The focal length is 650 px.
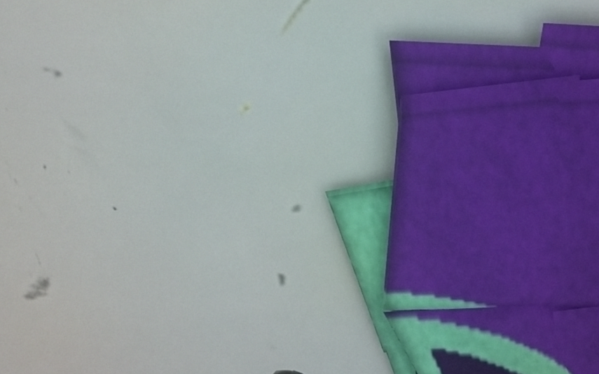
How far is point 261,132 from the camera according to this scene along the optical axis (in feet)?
0.77

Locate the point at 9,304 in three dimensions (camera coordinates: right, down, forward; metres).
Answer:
(-0.136, 0.055, 0.317)

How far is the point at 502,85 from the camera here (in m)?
0.19

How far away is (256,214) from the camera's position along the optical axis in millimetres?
253

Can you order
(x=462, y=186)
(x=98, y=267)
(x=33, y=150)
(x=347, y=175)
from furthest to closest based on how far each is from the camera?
1. (x=98, y=267)
2. (x=33, y=150)
3. (x=347, y=175)
4. (x=462, y=186)

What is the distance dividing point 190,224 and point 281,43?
88 millimetres

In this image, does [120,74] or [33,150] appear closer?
[120,74]

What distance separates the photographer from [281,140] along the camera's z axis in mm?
233

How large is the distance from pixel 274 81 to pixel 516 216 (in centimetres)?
9.2

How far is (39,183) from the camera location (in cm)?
27.3

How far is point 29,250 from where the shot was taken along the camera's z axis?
0.967ft

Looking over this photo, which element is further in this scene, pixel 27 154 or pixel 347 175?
pixel 27 154

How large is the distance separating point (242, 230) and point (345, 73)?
0.263 feet

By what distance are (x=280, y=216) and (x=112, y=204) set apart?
0.232 ft

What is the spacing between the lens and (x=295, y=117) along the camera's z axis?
0.744 ft

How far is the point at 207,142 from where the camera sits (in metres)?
0.24

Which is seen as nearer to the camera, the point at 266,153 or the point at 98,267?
the point at 266,153

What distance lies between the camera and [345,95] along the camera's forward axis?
0.715ft

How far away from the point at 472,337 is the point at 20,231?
19.5 centimetres

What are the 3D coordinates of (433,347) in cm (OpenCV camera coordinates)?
(5.1, 6.1, 24.6)

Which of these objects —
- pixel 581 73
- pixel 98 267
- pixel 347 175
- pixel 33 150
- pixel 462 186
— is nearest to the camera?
pixel 581 73

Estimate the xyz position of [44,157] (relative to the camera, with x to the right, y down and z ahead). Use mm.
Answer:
(-101, -12, 265)

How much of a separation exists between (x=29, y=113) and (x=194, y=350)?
12.6cm
